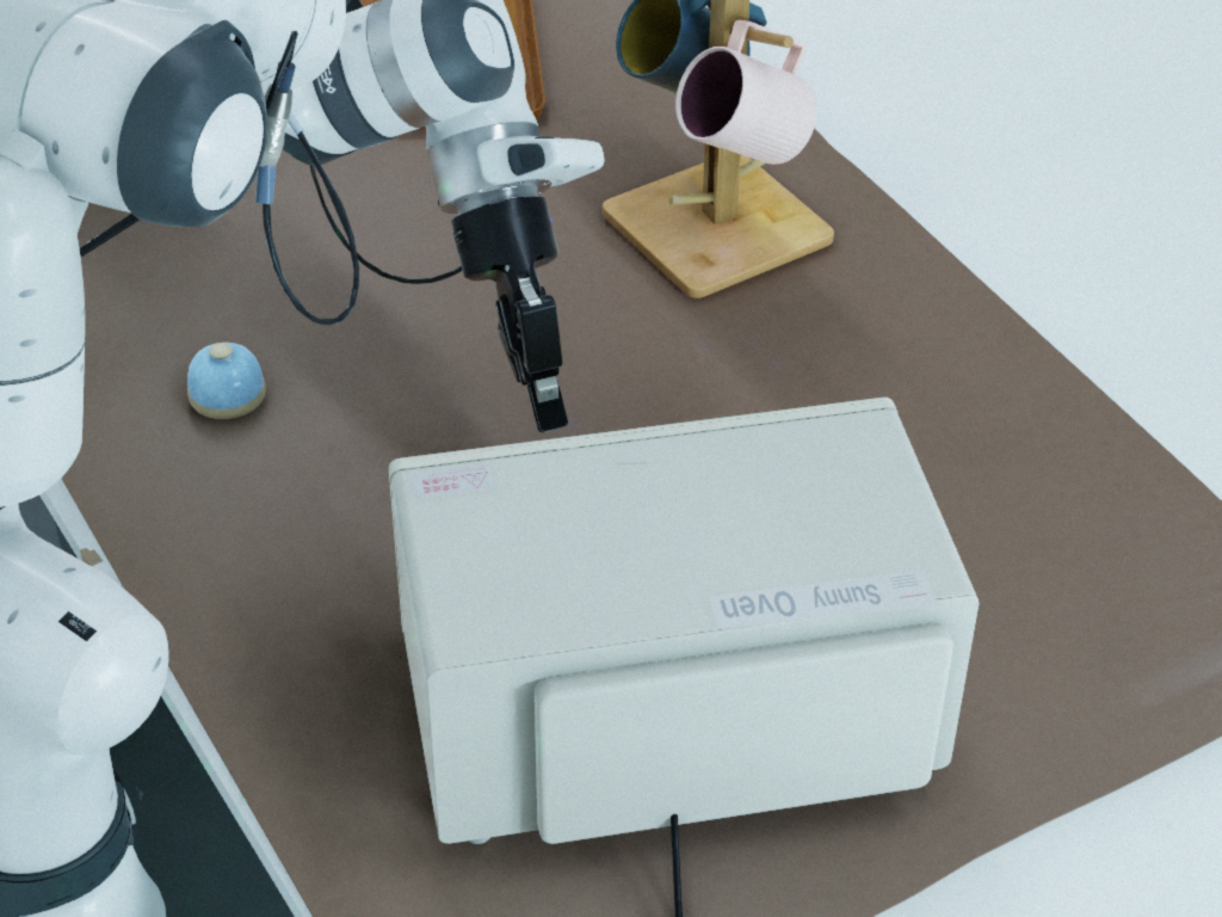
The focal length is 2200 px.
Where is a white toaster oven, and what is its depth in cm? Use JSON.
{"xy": [827, 648], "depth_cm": 139.7}
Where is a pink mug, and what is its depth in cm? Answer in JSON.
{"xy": [764, 125], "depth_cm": 185.0}
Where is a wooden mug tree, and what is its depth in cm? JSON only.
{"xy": [741, 229], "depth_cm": 200.6}
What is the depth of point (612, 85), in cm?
219.7
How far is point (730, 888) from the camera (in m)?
1.488
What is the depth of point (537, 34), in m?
2.265
